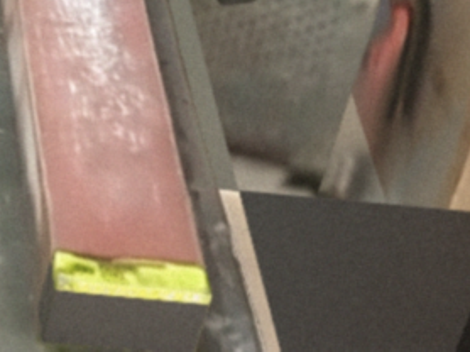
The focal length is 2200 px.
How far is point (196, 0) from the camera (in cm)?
193.1
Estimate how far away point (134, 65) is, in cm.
81.9
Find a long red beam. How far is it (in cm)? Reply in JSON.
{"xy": [109, 82], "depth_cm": 80.5}
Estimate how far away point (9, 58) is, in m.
0.84
